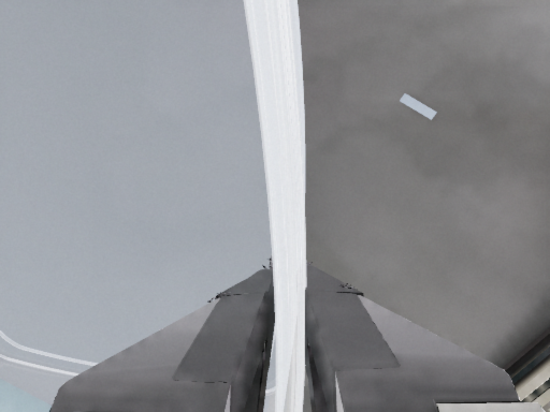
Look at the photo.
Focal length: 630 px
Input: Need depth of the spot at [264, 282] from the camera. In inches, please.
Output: 5.8
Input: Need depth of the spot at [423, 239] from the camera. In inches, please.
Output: 13.2
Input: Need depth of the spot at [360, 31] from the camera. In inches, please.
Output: 11.2
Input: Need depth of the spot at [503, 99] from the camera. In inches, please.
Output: 11.6
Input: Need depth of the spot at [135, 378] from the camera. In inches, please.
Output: 3.5
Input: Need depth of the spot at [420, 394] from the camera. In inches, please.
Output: 3.3
